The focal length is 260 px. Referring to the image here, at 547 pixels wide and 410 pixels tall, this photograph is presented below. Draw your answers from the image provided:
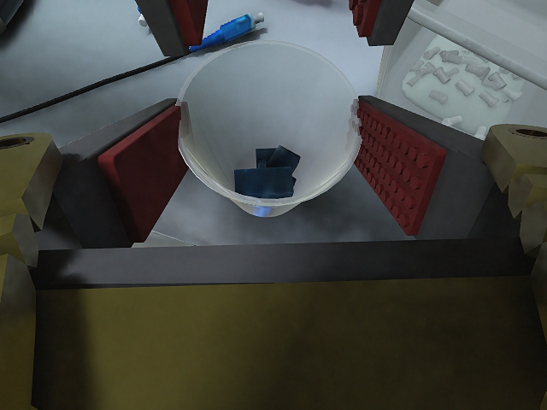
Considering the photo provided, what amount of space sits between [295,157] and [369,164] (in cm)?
5.2

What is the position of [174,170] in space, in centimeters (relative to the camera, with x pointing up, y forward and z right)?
(1.1, 8.1, -3.1)

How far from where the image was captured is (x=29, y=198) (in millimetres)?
27

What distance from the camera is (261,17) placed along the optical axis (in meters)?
0.18

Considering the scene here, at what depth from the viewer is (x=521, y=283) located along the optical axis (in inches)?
0.84

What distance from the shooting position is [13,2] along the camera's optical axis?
7.12 inches

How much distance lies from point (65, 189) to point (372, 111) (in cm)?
8.0

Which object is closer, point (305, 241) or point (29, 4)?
point (305, 241)

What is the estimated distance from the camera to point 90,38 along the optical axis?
7.22 inches

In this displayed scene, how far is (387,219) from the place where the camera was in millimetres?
148

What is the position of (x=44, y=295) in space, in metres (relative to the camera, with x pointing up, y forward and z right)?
(-0.007, 0.021, -0.018)

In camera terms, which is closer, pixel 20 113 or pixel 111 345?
pixel 111 345

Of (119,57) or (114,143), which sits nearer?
(114,143)

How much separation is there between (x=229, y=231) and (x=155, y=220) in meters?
0.08

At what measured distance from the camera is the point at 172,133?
8.0cm

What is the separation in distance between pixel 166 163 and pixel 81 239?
35 mm

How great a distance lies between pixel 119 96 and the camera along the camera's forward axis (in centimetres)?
16.9
